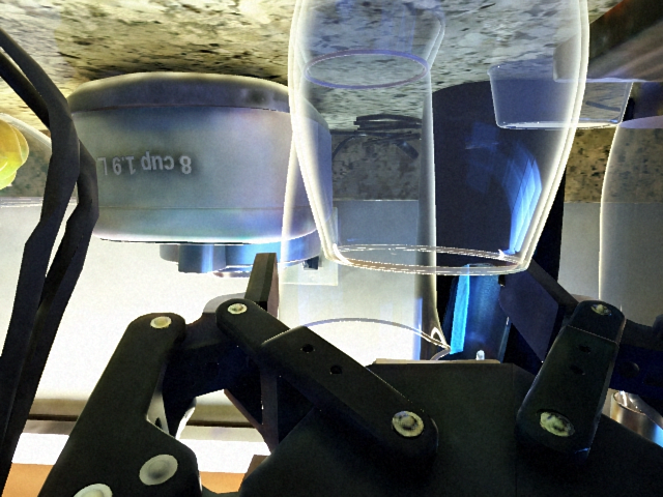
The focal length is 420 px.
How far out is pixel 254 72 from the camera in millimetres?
312

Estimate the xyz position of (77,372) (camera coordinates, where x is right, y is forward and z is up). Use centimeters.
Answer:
(-42.8, 71.4, -20.9)

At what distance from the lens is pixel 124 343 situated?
0.098 meters

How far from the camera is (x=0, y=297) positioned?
70.3cm

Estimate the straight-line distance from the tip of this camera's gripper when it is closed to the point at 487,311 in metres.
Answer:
0.280

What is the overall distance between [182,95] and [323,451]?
0.264m

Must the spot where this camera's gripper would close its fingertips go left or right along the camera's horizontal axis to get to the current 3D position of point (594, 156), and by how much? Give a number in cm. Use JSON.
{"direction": "right", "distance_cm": 34.3}

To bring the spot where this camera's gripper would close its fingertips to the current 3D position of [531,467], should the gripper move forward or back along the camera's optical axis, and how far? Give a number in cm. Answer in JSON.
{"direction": "back", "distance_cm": 10.0}

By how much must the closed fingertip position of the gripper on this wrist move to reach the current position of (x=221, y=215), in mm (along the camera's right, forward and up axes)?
(-101, 128, 29)

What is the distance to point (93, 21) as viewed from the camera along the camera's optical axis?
0.215 m

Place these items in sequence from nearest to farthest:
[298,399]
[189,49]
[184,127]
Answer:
[298,399] < [189,49] < [184,127]

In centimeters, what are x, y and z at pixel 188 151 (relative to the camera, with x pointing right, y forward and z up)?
(-9.9, 29.3, 6.7)

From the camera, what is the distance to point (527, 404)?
0.253 ft

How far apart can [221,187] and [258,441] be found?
1.596ft

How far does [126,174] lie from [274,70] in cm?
12.9

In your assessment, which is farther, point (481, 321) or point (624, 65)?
point (481, 321)

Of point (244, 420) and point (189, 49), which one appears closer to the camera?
point (189, 49)

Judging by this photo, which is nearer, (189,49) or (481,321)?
(189,49)

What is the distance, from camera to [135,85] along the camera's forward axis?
0.915ft

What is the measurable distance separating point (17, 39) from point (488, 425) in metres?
0.307

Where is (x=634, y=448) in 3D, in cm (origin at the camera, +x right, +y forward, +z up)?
(5.5, 7.7, -3.6)

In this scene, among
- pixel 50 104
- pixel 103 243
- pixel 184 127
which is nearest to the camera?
pixel 50 104

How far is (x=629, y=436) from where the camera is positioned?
0.261ft

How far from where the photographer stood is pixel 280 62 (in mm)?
285

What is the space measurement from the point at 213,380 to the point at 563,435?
80 millimetres

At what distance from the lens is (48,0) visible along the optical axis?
7.54 inches

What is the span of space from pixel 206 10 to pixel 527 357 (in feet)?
1.319
